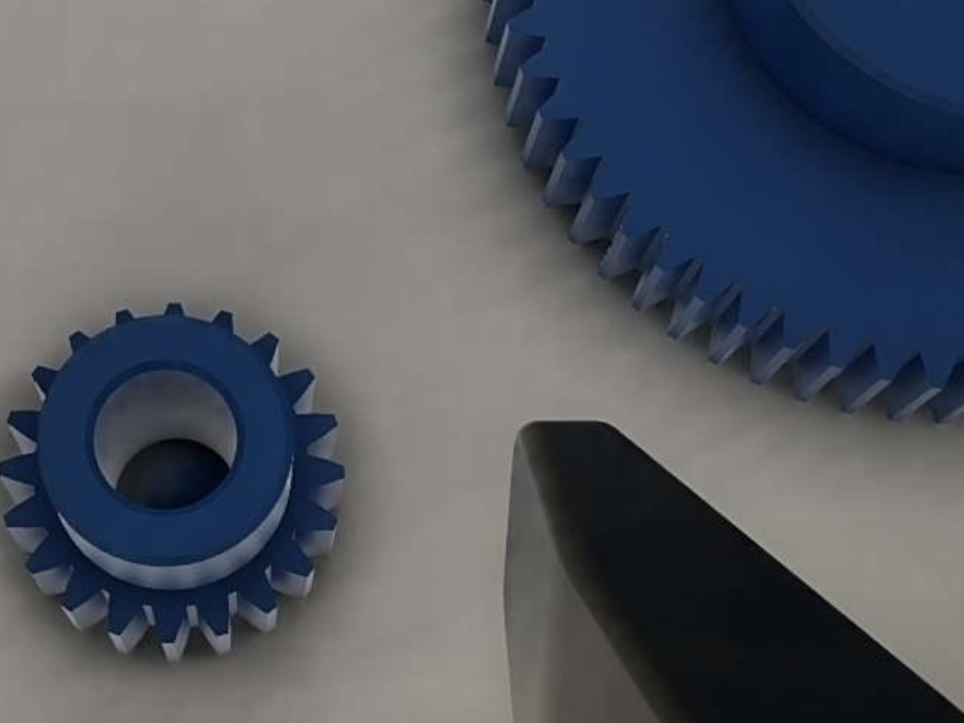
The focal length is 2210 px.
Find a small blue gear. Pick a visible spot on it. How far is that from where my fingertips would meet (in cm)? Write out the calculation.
Where the fingertips would meet: at (149, 522), depth ~ 10.2 cm
Small blue gear: at (273, 427), depth ~ 13.2 cm
Ahead = object depth - fingertip depth = 13.2 - 10.2 = 3.0 cm
Right of the fingertips ~ 0.6 cm
Down from the fingertips ~ -0.4 cm
Total distance = sqrt(ahead**2 + right**2 + down**2) = sqrt(3.0**2 + 0.6**2 + (-0.4)**2) = 3.1 cm
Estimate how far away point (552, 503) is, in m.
0.09
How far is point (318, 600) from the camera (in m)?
0.15
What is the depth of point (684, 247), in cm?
14.5
